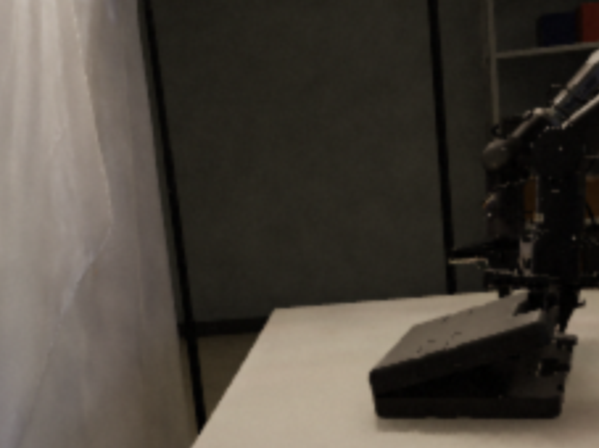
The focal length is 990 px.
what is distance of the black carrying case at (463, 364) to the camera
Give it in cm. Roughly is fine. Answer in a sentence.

Along the camera's viewing axis, the black carrying case at (463, 364) is 112 centimeters out.

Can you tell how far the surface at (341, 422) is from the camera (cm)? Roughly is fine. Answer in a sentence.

The surface at (341, 422) is at a depth of 116 centimeters.

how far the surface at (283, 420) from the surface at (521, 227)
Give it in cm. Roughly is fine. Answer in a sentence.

The estimated distance from the surface at (521, 227) to the surface at (283, 420) is 48 centimeters.

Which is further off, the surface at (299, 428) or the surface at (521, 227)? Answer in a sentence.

Between the surface at (299, 428) and the surface at (521, 227), the object deeper in the scene is the surface at (521, 227).

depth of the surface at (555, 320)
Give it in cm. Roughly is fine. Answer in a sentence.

The depth of the surface at (555, 320) is 118 centimeters.

